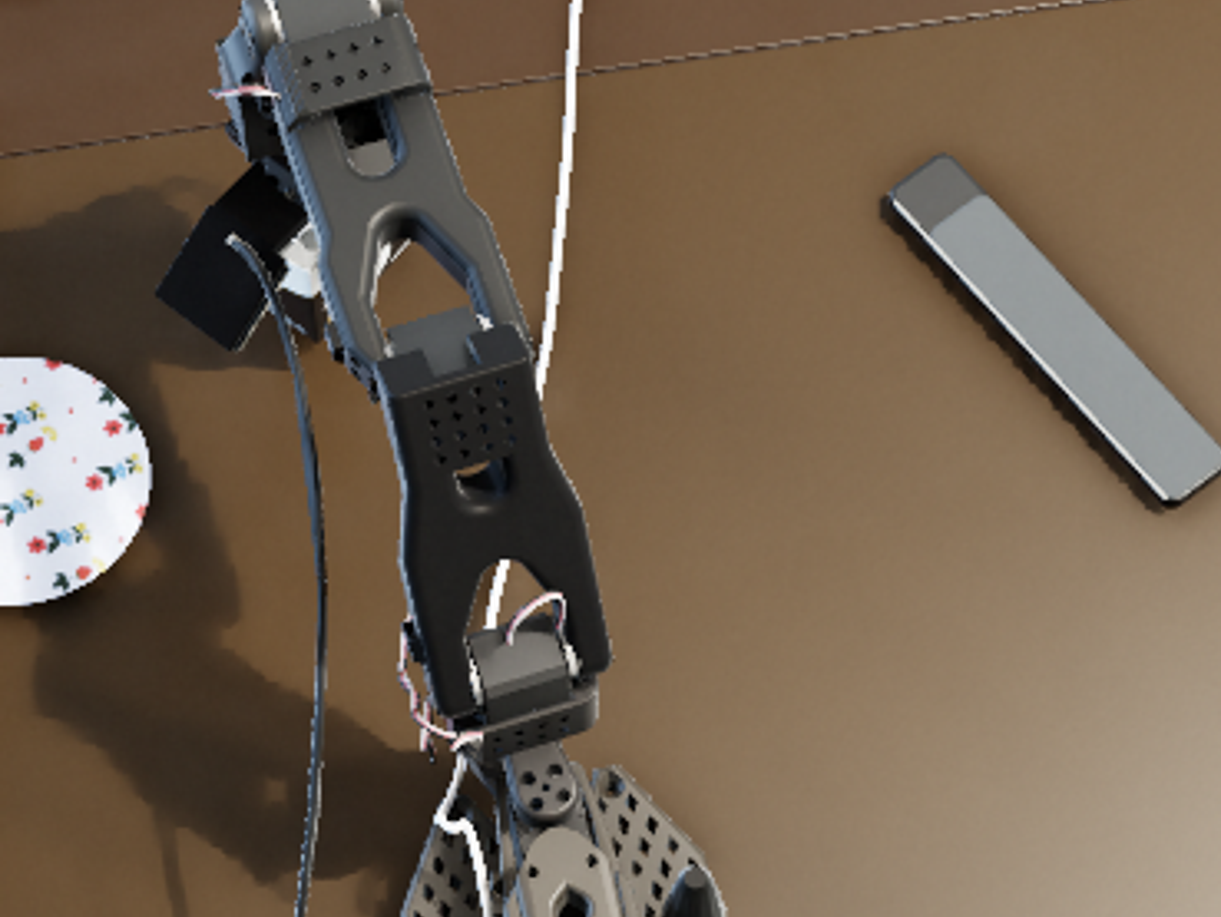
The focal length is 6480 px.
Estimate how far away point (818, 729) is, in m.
2.371
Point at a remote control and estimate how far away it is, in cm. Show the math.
Position in the image: (1120, 388)
Opposite edges: (911, 172), (1203, 489)
Size in the image = sqrt((1203 - 911)^2 + (489 - 172)^2) = 431 px
True size ≈ 16.8 cm
Distance = focal length * true size / size in the image = 6480 * 16.8 / 431 = 252.6 cm
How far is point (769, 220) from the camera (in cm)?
245.3
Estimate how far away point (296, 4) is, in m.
2.213
